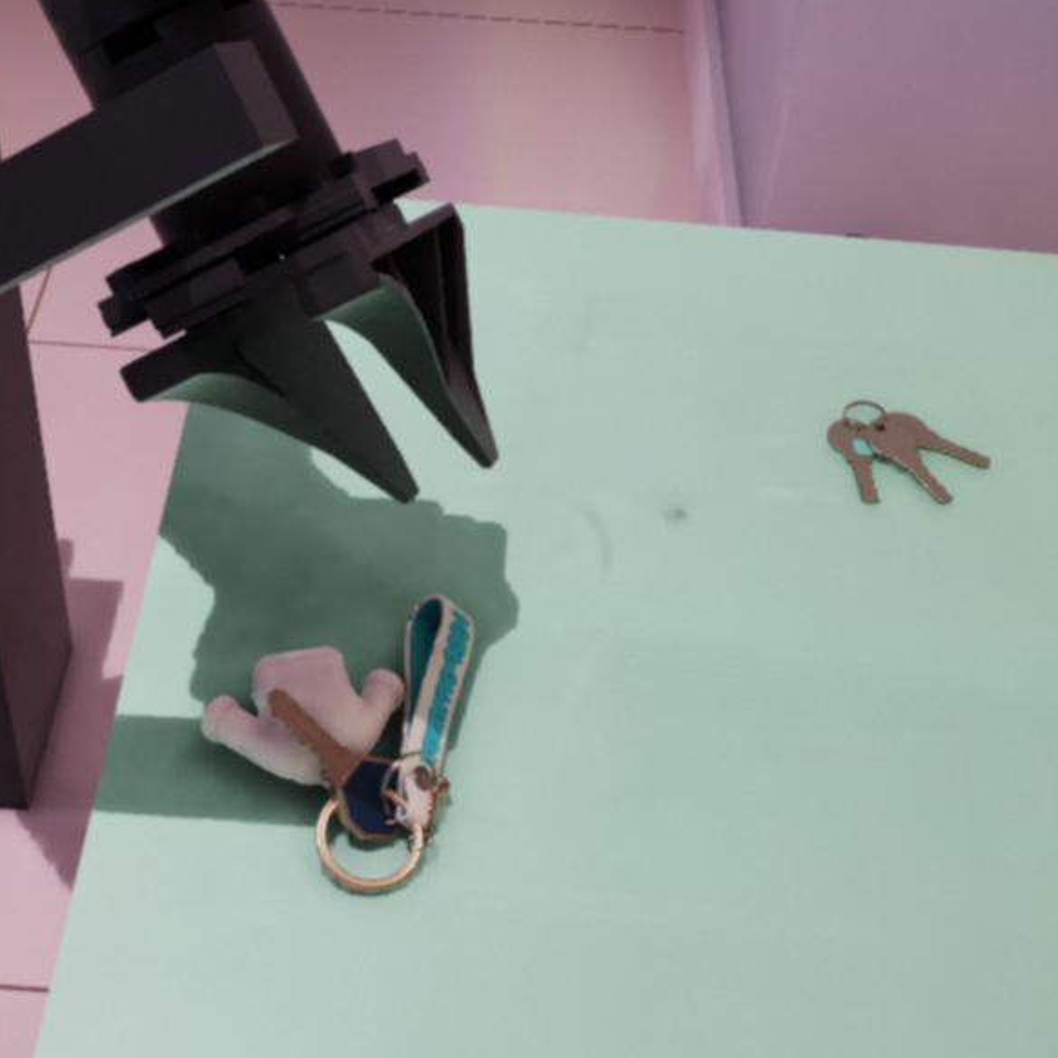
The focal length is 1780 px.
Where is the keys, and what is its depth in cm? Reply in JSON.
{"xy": [895, 428], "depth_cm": 66.6}
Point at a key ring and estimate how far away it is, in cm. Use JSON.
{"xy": [317, 701], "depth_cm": 52.5}
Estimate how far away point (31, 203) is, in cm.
41.2
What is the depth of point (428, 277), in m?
0.52
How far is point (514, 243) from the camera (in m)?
0.74
